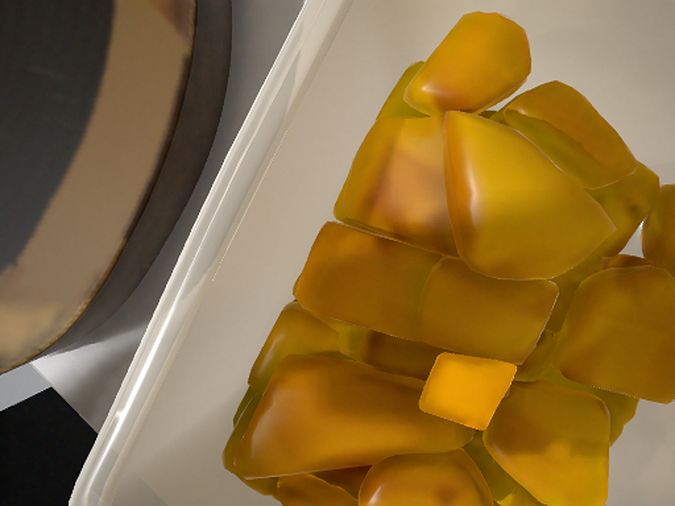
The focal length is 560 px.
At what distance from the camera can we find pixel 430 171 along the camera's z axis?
0.440 ft

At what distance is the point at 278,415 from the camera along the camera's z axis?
142 millimetres

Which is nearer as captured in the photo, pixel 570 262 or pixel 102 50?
pixel 570 262

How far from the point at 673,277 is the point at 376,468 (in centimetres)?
8.7

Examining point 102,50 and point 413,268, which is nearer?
point 413,268

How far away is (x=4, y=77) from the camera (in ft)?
0.52

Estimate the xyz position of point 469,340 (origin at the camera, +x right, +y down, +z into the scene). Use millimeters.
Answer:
(31, 20, 131)

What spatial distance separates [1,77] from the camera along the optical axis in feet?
0.52

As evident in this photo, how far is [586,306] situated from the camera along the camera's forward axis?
138mm

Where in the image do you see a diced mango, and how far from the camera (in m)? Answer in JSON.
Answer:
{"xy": [371, 285], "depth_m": 0.136}

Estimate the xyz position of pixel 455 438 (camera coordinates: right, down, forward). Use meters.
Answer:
(0.030, 0.047, 0.141)

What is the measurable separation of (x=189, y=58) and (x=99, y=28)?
0.088 ft

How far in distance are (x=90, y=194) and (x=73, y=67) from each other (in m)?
0.04

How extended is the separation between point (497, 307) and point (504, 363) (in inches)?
0.53

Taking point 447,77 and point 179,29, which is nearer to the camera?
point 447,77

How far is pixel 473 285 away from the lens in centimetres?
12.6

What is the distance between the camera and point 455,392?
5.18 inches

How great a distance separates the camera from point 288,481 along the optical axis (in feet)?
0.49
